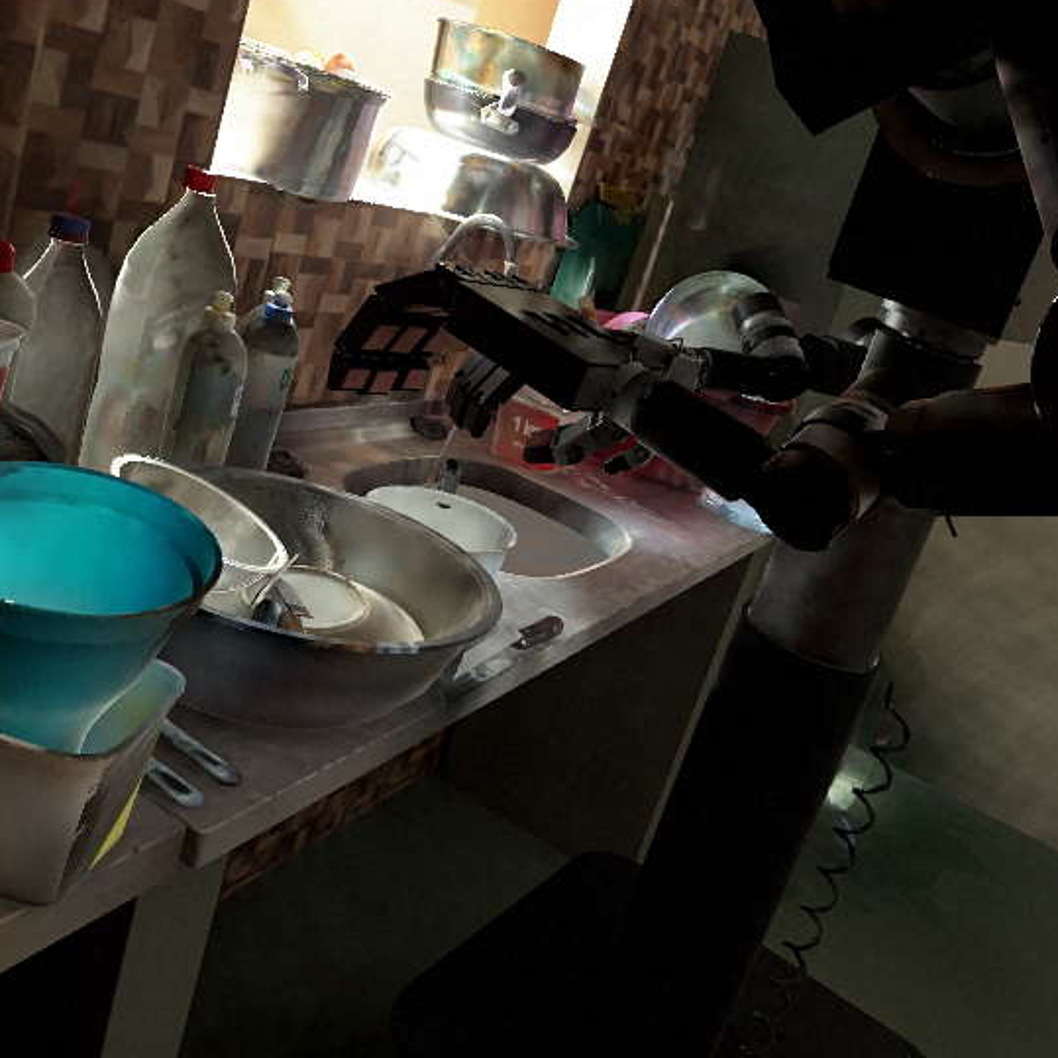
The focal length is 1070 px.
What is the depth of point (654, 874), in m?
1.252
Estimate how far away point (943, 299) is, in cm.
95.5
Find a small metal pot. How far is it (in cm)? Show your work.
Position in the image: (462, 65)
Opposite edges: (434, 46), (578, 90)
Span in pixels = sqrt((578 - 434)**2 + (90 - 46)**2) = 151 px
Real span ~ 22.5 cm
Depth = focal length * real span / span in pixels = 1070 * 22.5 / 151 = 159.4 cm
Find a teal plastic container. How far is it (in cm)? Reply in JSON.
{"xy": [42, 627], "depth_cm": 52.6}
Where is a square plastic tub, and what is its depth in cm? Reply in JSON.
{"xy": [38, 817], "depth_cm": 58.0}
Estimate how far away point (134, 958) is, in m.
0.783
